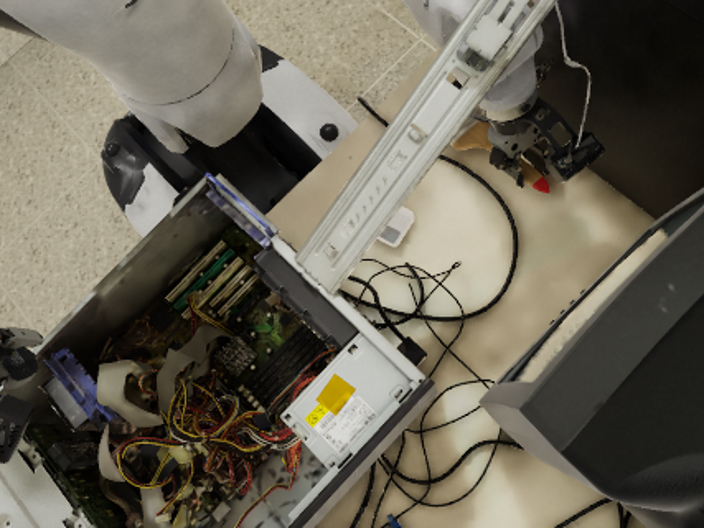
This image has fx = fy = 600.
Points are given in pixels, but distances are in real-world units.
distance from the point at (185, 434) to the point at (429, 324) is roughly 39.0 centimetres
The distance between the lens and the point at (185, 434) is 73.6 centimetres.
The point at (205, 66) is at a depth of 88.8 centimetres.
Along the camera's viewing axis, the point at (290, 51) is 199.7 centimetres out.
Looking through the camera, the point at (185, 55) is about 83.9 centimetres away.
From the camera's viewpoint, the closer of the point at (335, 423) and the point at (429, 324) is the point at (335, 423).
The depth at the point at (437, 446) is 86.8 centimetres.
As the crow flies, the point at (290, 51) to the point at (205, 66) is 118.4 centimetres.
